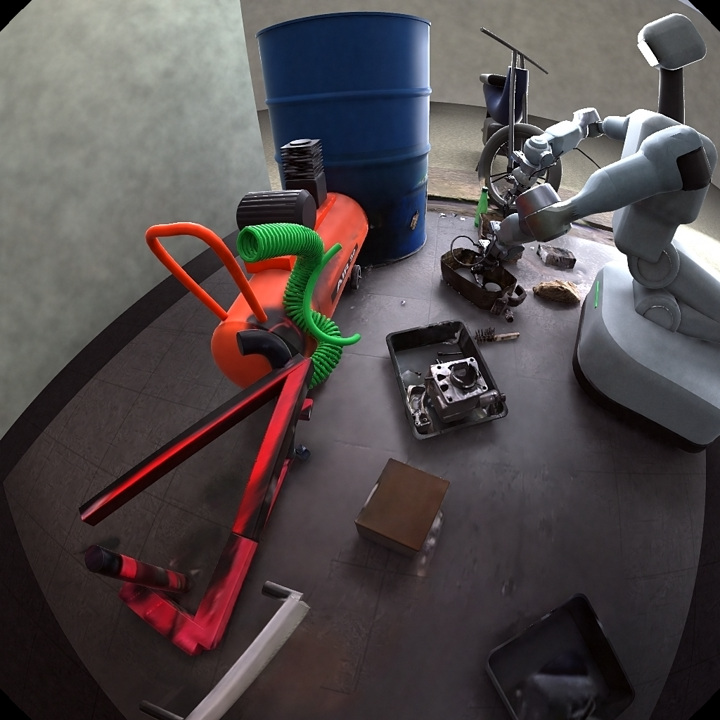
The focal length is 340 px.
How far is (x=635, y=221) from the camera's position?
1.868 feet

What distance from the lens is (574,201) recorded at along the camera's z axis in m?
0.499

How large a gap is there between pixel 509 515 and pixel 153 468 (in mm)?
750

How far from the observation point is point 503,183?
2103 millimetres

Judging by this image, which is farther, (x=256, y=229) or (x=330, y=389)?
(x=330, y=389)

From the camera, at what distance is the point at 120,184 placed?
1019 millimetres

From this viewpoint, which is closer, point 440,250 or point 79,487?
point 79,487

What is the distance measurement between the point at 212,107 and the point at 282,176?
62.7 cm

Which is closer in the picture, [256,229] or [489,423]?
[256,229]

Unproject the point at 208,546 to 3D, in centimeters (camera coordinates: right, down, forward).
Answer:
(-36.4, 44.8, 66.3)

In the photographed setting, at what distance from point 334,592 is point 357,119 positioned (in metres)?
1.289

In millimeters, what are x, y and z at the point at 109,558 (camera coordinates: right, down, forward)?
(-411, 326, 373)

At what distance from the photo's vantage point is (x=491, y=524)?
67.1 cm

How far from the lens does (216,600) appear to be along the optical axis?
54.1 cm

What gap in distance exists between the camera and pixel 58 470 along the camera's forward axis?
0.775 m

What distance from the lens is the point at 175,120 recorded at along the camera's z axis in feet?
3.510

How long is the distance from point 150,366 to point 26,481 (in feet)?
2.303
